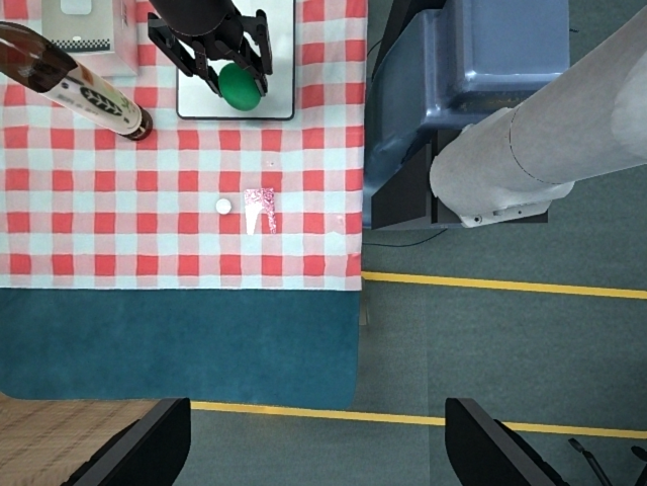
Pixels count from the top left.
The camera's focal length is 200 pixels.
As the crow flies, the surface at (73, 20) to the brown bottle near (71, 86) is 20.7 cm.
Measured from the camera, the brown bottle near (71, 86) is 25.9 cm away.
From where the picture was taken, the green ball near (247, 93) is about 30.0 cm away.
The distance between the camera and the surface at (146, 21) comes out to 37.6 cm.
Looking through the camera, the surface at (148, 322) is about 37.9 cm away.
The image puts the surface at (73, 20) at a depth of 33.2 cm.
Looking through the camera, the surface at (4, 450) is about 41.0 cm away.
